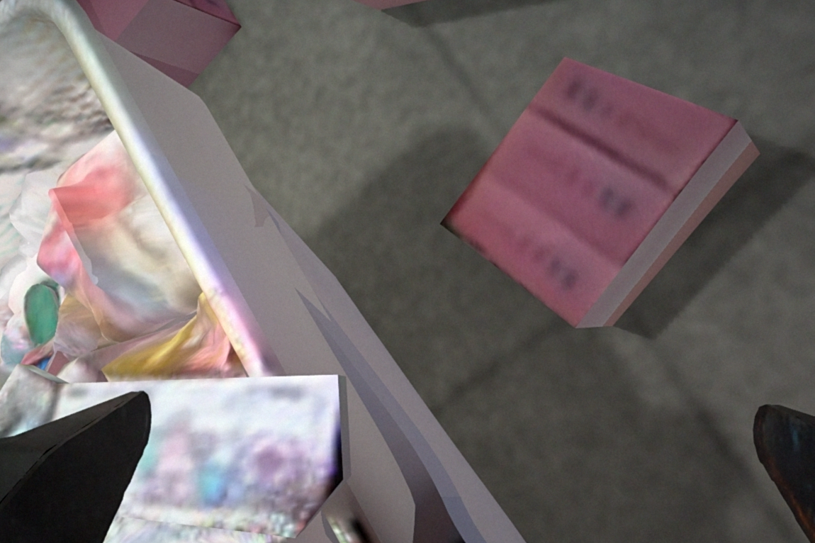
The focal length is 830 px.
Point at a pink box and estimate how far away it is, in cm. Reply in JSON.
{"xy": [575, 207], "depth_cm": 29.9}
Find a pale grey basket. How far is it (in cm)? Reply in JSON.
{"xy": [458, 524], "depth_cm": 24.9}
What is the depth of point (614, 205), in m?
0.292
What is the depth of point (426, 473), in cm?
25.6
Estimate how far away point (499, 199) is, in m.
0.313
